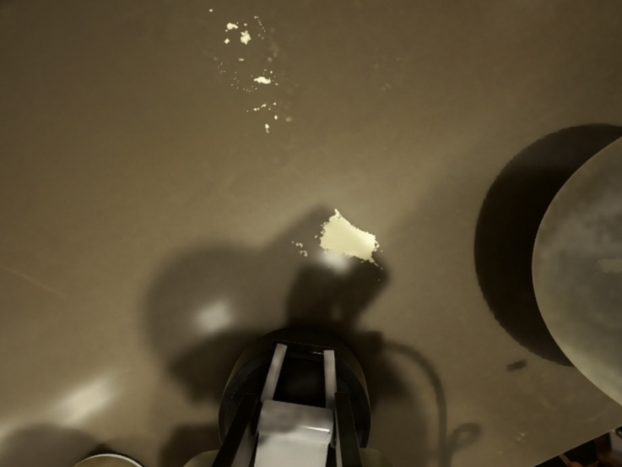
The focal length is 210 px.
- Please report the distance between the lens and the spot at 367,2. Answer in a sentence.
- Its depth is about 14.3 cm.
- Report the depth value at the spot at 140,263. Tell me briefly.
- 14.6 cm, roughly.
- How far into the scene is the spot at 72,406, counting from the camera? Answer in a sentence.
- It's roughly 14.6 cm from the lens.
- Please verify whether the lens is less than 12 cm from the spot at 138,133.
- no
